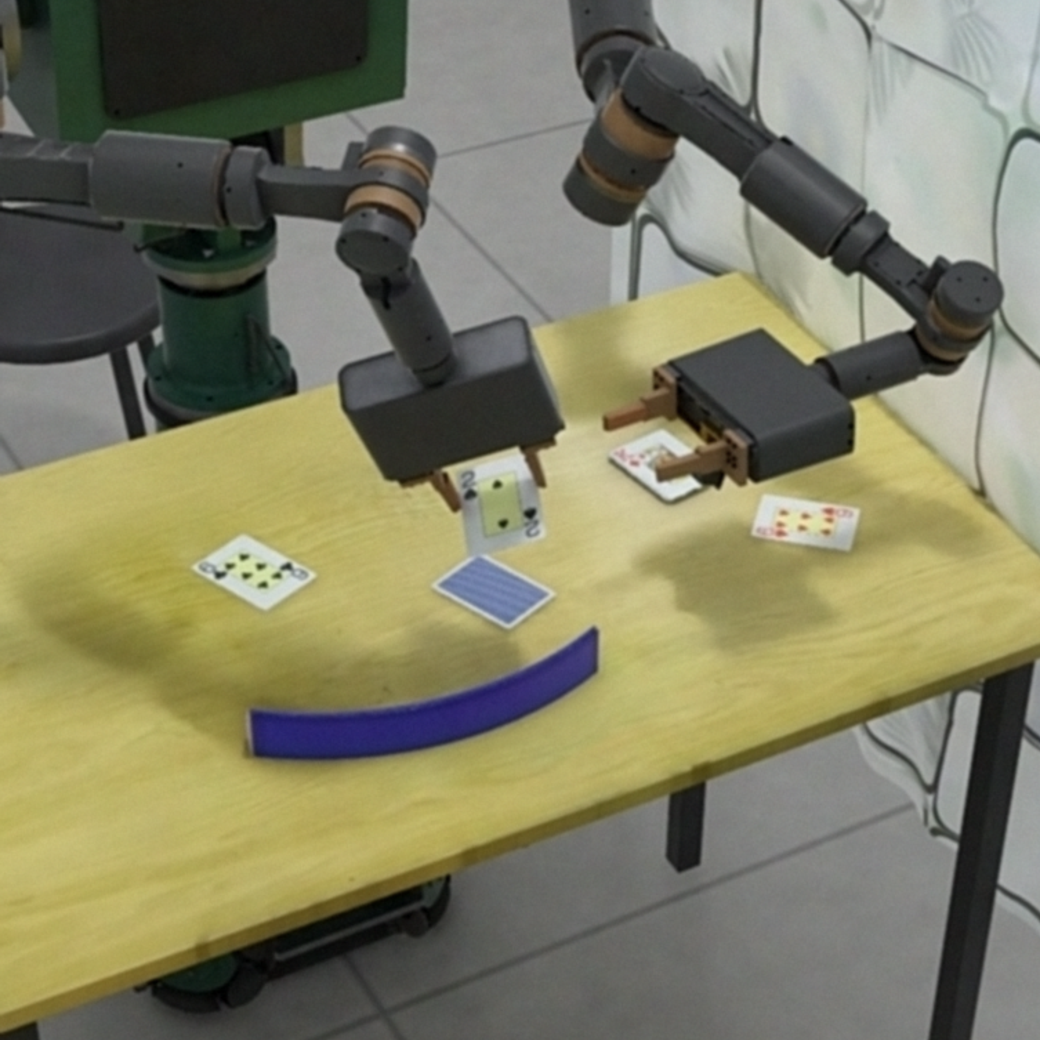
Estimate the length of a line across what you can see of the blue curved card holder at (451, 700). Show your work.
Physical span ≈ 28.2 cm
Edge pixels: (251, 750), (599, 665)
Span in the image = sqrt((599 - 251)^2 + (750 - 665)^2) = 358 px
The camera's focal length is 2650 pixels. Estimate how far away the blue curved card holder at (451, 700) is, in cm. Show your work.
Distance from the camera = focal length * physical span / span in the image = 2650 * 28.2 / 358 = 208.7 cm
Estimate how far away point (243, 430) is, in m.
2.35
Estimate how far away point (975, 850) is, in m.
2.39
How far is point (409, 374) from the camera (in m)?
1.90
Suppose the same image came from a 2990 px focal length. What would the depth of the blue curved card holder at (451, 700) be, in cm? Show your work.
Distance from the camera = focal length * physical span / span in the image = 2990 * 28.2 / 358 = 235.5 cm
